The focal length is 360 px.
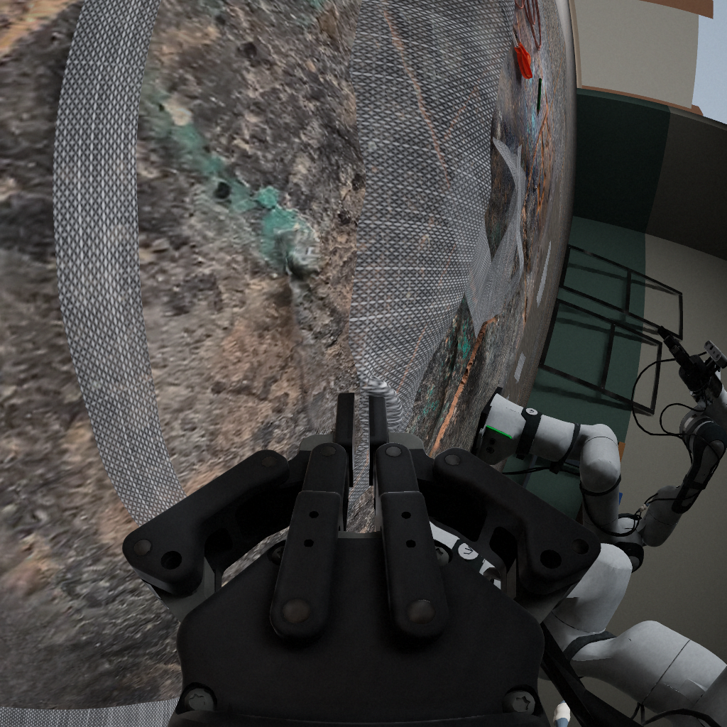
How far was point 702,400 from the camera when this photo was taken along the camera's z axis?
22.96 inches

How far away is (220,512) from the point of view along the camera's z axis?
88 millimetres

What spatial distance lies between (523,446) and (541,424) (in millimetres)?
75

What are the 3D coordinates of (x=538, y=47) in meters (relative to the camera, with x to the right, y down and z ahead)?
(0.453, -0.819, 0.579)

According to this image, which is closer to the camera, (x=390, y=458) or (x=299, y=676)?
(x=299, y=676)

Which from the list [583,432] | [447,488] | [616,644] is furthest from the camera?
[583,432]

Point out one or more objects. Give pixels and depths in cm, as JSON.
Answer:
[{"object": "narrow gray mesh strip", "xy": [123, 378], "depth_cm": 12.0}]

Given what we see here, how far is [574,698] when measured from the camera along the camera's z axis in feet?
0.137

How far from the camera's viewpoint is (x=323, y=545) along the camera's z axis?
0.074 m

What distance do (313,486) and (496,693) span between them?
72mm

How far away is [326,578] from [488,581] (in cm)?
3.9

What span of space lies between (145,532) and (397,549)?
0.067 metres

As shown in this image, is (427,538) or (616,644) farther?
(616,644)

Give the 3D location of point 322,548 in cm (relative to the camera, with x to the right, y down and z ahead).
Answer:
(-0.9, 4.2, 7.3)

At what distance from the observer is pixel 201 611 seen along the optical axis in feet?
0.199

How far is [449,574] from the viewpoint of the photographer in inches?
2.85

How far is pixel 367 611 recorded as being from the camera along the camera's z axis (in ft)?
0.211

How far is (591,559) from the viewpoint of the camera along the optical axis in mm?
67
